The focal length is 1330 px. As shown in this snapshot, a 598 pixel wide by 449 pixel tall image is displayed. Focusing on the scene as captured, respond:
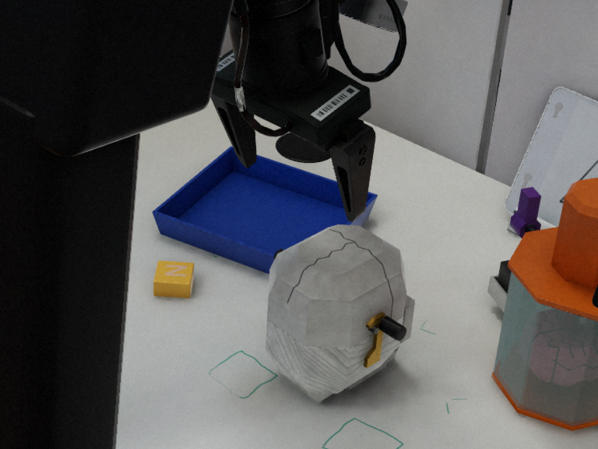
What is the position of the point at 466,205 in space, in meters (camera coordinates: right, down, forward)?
(0.152, -0.017, 1.199)

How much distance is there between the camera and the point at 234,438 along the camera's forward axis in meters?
0.932

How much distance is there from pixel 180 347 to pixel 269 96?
10.28 inches

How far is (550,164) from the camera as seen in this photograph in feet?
3.789

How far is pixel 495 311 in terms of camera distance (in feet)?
3.513

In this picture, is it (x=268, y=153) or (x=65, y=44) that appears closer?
(x=65, y=44)

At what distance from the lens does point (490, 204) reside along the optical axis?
3.944ft

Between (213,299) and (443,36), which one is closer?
(213,299)

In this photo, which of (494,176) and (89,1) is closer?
(89,1)

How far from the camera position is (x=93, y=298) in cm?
40.1

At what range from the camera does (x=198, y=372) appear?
0.989 m

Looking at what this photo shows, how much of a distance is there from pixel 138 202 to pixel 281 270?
0.290 m

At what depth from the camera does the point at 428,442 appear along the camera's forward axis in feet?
3.083

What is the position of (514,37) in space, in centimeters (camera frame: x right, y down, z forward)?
(19.0, -16.4, 116.7)

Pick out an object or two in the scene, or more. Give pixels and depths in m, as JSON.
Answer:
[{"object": "skull", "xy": [334, 363], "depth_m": 0.924}, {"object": "yellow block", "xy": [181, 281], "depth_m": 1.056}, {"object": "skullcap", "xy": [338, 263], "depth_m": 0.914}, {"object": "purple-topped holder", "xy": [529, 210], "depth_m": 1.000}]

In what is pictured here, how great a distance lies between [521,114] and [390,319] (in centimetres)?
34.7

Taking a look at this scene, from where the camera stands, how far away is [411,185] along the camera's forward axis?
1.221m

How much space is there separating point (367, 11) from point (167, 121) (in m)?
0.501
